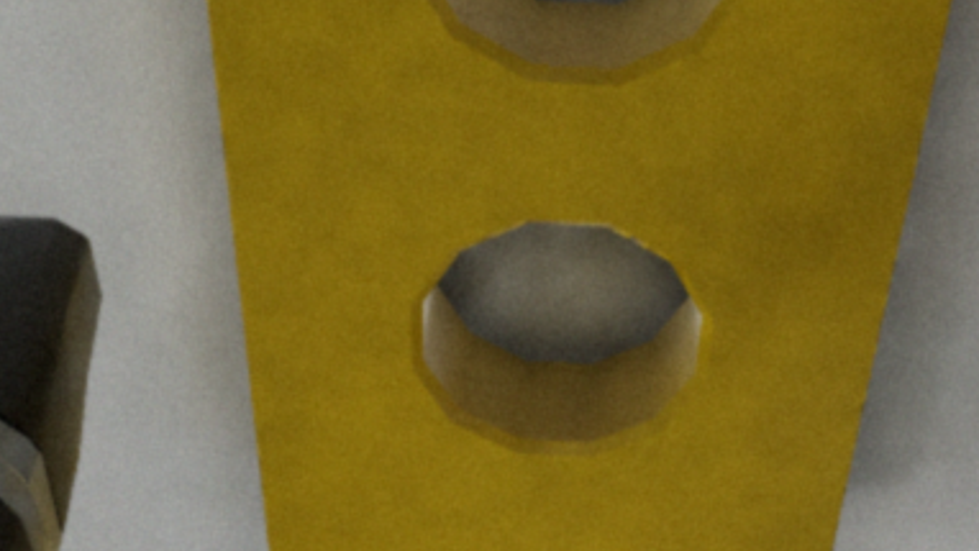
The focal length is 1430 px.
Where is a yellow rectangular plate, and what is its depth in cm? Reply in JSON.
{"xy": [744, 429], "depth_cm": 13.7}
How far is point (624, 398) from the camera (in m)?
0.142
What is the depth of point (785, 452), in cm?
13.8
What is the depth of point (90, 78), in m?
0.131
